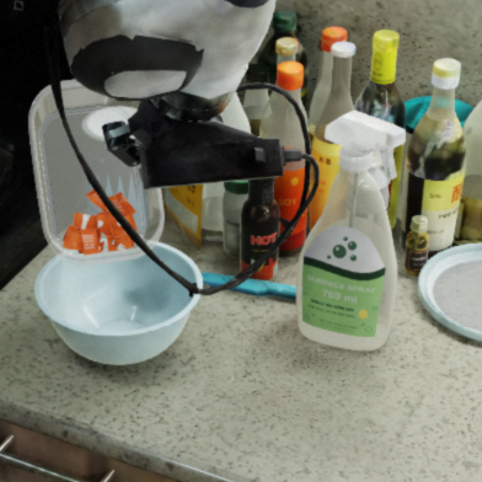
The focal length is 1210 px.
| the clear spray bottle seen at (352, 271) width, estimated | 0.10 metres |
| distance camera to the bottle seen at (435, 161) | 1.40 metres |
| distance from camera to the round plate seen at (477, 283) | 1.43 metres |
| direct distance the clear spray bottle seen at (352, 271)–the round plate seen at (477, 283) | 0.23 metres |
